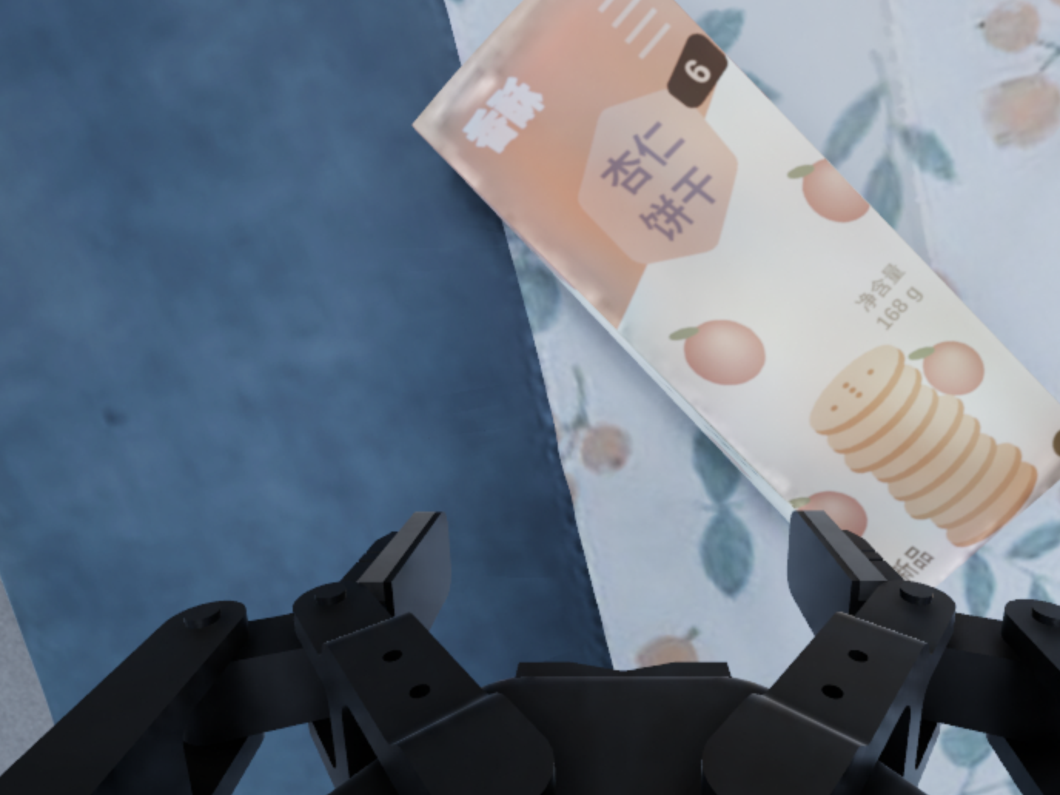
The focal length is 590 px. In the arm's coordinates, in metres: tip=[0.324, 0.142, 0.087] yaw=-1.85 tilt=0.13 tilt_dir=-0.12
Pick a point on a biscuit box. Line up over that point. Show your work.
Biscuit box: pixel (566, 154)
Going straight down, the gripper lands at: (620, 462)
Gap right in the picture ≈ -0.018 m
Gap up in the picture ≈ 0.112 m
Picture right, in the arm's axes = (cos(yaw), sin(yaw)) = (cos(-1.85), sin(-1.85)) = (-0.276, -0.961)
Picture up, in the arm's axes = (-sin(yaw), cos(yaw)) = (0.961, -0.276)
Move = gap right × picture right + gap up × picture up = -0.018 × (-0.276, -0.961) + 0.112 × (0.961, -0.276) = (0.113, -0.014) m
Target = tip + move = (0.324, 0.142) + (0.113, -0.014) = (0.437, 0.128) m
Distance to move = √(0.113² + (-0.014)²) = 0.114 m
Lined up to begin with (within 0.02 m)? 0.114 ≥ 0.02, so no
